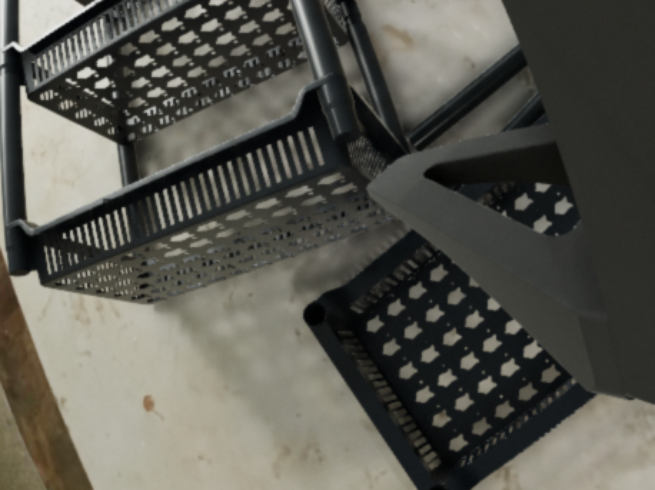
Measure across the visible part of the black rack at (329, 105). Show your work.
Actual size: about 25.1 cm
Edge pixels: (58, 289), (391, 133)
Size in the image = sqrt((391 - 58)^2 + (289 - 133)^2) = 368 px
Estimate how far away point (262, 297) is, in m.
0.496
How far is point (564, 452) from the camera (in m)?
0.364
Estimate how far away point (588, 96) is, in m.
0.060
